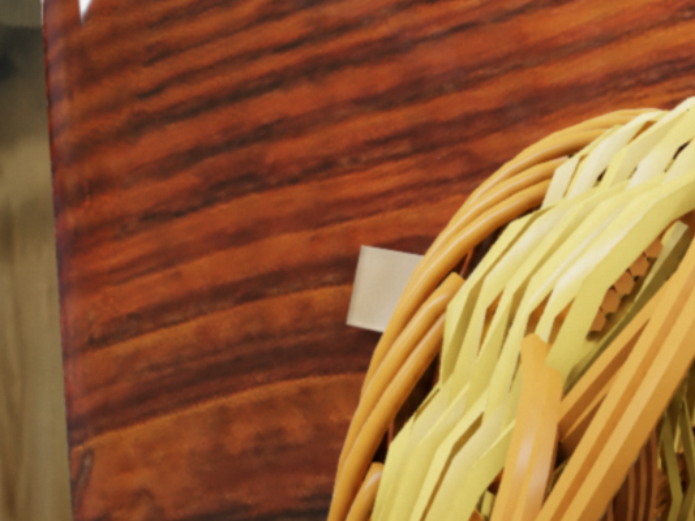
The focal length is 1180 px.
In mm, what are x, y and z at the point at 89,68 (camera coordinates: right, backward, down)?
(-119, -536, -88)

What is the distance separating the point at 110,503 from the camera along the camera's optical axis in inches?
19.69

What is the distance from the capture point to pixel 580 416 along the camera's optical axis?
10.4 cm

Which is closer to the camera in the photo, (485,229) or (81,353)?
(485,229)

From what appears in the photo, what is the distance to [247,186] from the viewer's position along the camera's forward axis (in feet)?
1.618

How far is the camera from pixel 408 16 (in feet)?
1.538

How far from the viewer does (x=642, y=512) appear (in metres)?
0.174

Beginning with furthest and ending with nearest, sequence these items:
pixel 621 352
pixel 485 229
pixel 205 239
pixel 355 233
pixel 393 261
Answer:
1. pixel 205 239
2. pixel 355 233
3. pixel 393 261
4. pixel 485 229
5. pixel 621 352

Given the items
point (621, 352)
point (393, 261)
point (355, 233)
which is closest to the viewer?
point (621, 352)

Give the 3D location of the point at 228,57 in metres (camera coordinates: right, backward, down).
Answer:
(-0.051, -0.505, -0.087)

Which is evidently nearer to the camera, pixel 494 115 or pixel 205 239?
pixel 494 115

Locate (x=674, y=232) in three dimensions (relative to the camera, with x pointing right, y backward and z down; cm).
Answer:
(3.1, -11.2, -0.3)

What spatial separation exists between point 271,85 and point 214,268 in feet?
0.266

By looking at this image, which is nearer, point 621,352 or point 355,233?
point 621,352

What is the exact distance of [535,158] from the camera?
148 mm

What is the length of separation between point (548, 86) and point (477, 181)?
0.144ft

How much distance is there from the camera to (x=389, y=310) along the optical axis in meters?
0.424

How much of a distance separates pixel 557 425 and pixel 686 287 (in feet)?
0.057

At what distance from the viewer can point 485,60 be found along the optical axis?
45.2 centimetres

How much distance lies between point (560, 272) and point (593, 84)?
32.8 cm

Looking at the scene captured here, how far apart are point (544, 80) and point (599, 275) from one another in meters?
0.342

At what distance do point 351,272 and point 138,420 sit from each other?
11.4cm

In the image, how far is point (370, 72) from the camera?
47.4cm
